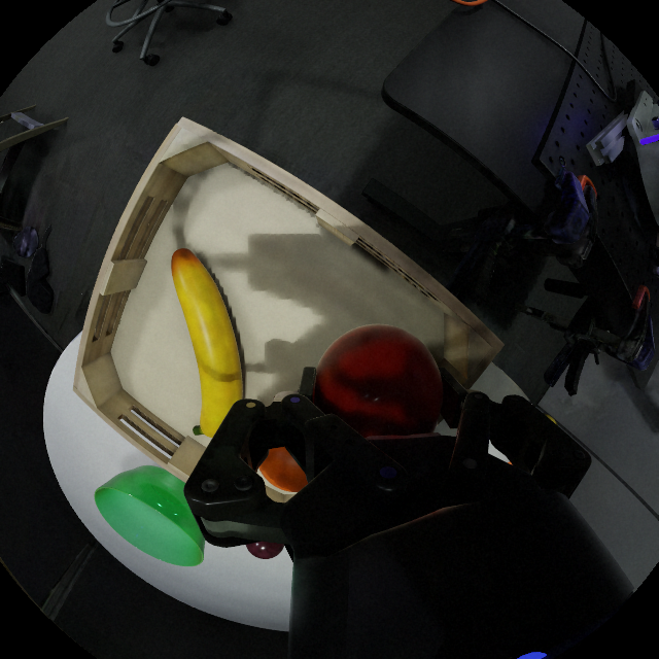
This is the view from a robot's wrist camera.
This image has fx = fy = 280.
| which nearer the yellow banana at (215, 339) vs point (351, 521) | Point (351, 521) |
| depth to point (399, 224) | 0.906 m |
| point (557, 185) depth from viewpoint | 0.163 m |
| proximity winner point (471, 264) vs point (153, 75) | Point (471, 264) |
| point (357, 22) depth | 0.657 m |
